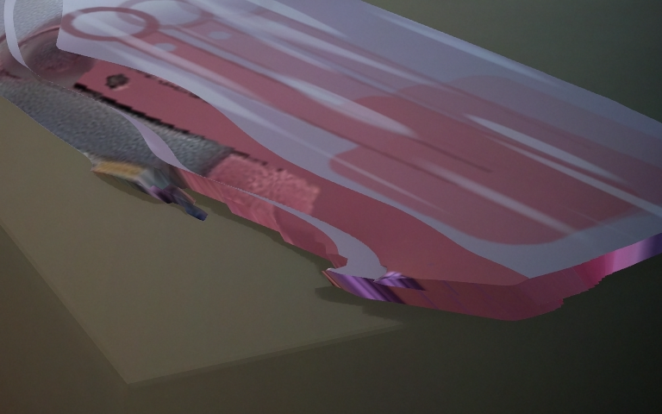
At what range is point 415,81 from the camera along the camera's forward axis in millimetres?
623

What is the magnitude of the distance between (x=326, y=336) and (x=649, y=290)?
96mm

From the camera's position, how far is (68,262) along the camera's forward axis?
21.08 inches

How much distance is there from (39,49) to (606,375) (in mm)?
215

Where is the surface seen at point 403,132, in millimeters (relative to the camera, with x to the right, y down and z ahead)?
(21, -21, 586)

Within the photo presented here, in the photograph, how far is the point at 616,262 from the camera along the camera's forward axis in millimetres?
523

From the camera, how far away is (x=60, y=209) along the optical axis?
1.854 feet

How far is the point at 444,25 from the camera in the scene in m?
0.712

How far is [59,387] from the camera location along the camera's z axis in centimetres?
53.1

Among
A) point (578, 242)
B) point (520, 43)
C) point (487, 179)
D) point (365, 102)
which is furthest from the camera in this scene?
point (520, 43)

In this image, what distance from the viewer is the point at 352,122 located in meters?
0.592

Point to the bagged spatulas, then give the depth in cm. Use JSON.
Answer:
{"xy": [128, 165], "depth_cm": 58.3}

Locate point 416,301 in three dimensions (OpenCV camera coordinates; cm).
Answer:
(2.2, 2.4, 51.7)

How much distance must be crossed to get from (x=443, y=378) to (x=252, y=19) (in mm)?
188

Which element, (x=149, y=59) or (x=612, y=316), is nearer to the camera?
(x=612, y=316)

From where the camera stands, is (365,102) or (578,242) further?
(365,102)

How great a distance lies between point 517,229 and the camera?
1.737 feet

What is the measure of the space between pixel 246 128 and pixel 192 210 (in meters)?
0.034
